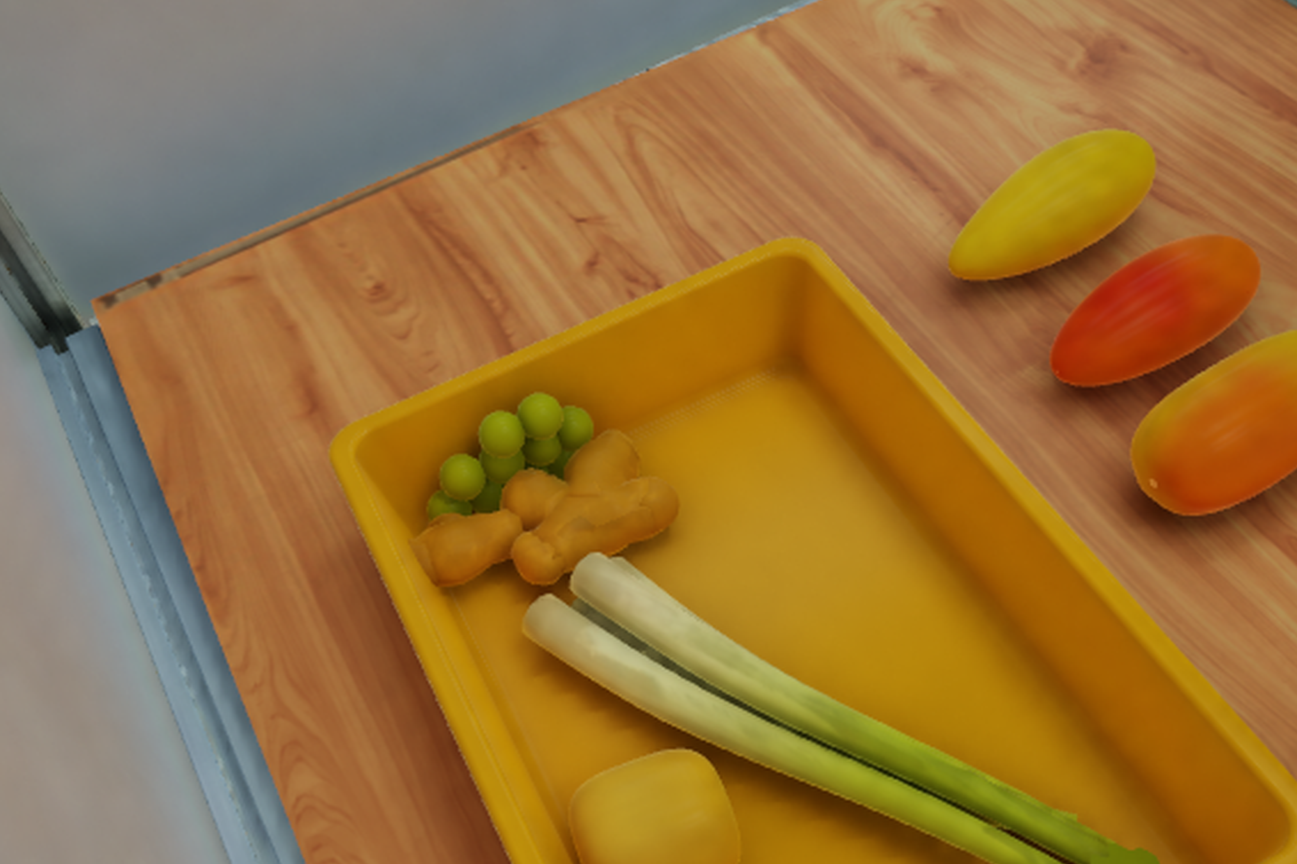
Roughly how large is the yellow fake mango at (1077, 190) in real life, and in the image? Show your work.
Physical size ≈ 11.9 cm
Opposite edges: (953, 273), (1147, 144)
Size in the image = √((1147 − 953)² + (273 − 144)²) = 233 px
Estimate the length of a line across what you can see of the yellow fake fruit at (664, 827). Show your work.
Physical size ≈ 6.0 cm
Opposite edges: (578, 857), (730, 806)
Size in the image = √((730 − 578)² + (857 − 806)²) = 160 px
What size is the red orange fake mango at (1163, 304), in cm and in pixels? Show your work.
Physical size ≈ 11.2 cm
Opposite edges: (1053, 371), (1253, 251)
Size in the image = √((1253 − 1053)² + (371 − 251)²) = 233 px
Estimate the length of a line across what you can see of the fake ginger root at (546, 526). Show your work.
Physical size ≈ 5.4 cm
Opposite edges: (520, 470), (568, 572)
Size in the image = √((568 − 520)² + (572 − 470)²) = 113 px
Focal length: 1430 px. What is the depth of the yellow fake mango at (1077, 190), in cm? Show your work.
Distance = focal length × physical size ÷ size in the image = 1430 × 11.9 ÷ 233 = 73.0 cm
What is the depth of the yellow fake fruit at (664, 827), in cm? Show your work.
Distance = focal length × physical size ÷ size in the image = 1430 × 6.0 ÷ 160 = 53.6 cm
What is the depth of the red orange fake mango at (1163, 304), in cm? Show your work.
Distance = focal length × physical size ÷ size in the image = 1430 × 11.2 ÷ 233 = 68.7 cm
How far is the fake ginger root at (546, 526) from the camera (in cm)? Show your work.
Distance = focal length × physical size ÷ size in the image = 1430 × 5.4 ÷ 113 = 68.3 cm
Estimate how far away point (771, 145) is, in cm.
83.8
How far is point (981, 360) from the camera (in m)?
0.712
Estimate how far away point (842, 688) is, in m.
0.610
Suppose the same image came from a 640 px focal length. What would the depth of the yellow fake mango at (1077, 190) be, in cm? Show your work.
Distance = focal length × physical size ÷ size in the image = 640 × 11.9 ÷ 233 = 32.7 cm
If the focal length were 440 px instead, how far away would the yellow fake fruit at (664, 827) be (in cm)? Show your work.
Distance = focal length × physical size ÷ size in the image = 440 × 6.0 ÷ 160 = 16.5 cm
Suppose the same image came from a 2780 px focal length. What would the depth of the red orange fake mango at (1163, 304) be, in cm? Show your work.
Distance = focal length × physical size ÷ size in the image = 2780 × 11.2 ÷ 233 = 133.6 cm
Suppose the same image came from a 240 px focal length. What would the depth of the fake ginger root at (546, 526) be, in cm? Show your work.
Distance = focal length × physical size ÷ size in the image = 240 × 5.4 ÷ 113 = 11.5 cm
